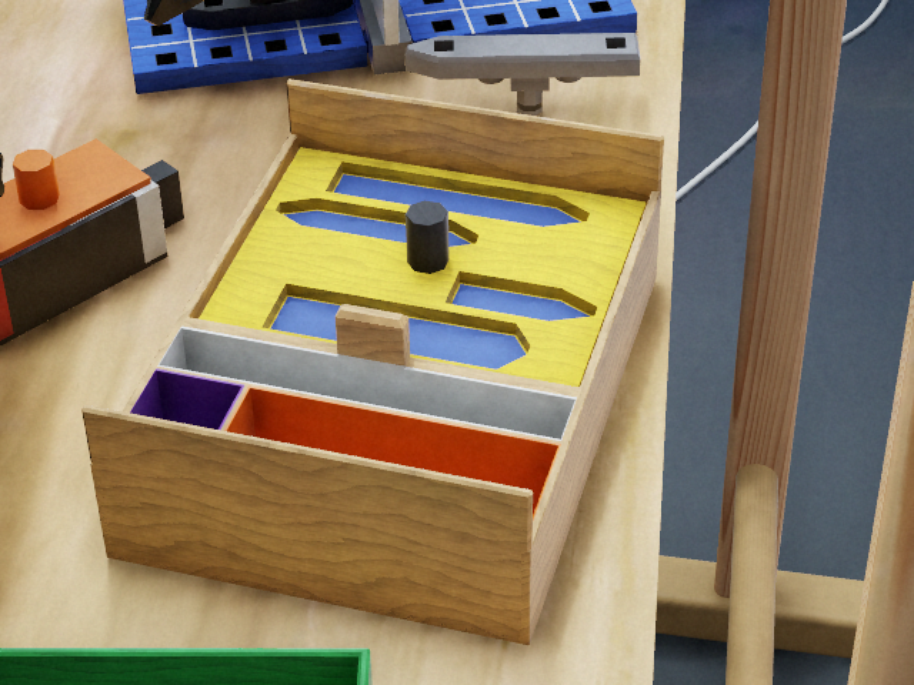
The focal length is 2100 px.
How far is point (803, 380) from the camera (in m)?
1.71
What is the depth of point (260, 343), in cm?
65.9
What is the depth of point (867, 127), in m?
1.97
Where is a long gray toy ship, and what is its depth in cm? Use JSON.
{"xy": [499, 54], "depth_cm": 80.1}
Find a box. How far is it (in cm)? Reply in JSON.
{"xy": [116, 216], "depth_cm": 72.9}
